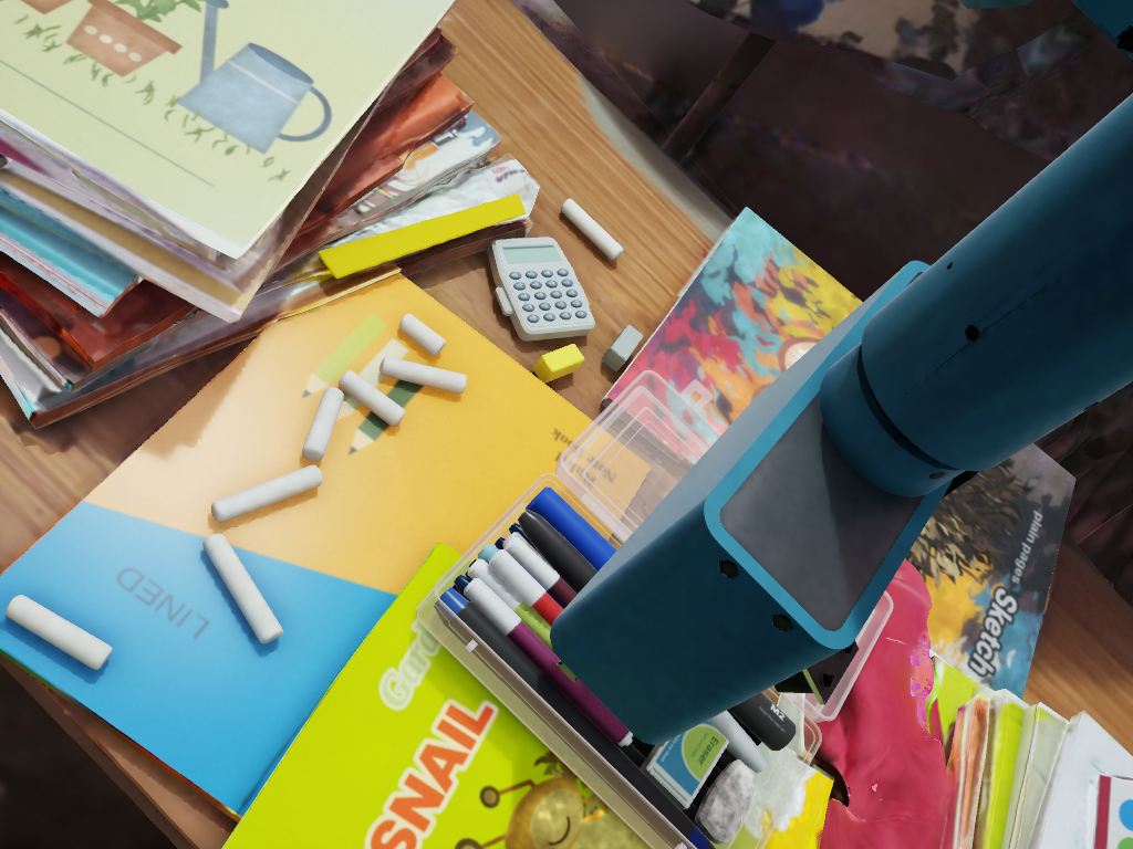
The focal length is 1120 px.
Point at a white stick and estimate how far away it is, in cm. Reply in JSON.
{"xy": [391, 369], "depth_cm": 49.0}
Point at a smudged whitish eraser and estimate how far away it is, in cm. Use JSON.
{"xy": [730, 785], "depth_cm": 43.8}
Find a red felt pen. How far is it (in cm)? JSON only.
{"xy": [526, 586], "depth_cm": 42.9}
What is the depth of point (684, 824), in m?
0.419
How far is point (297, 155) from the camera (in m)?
0.426
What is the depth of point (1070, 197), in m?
0.222
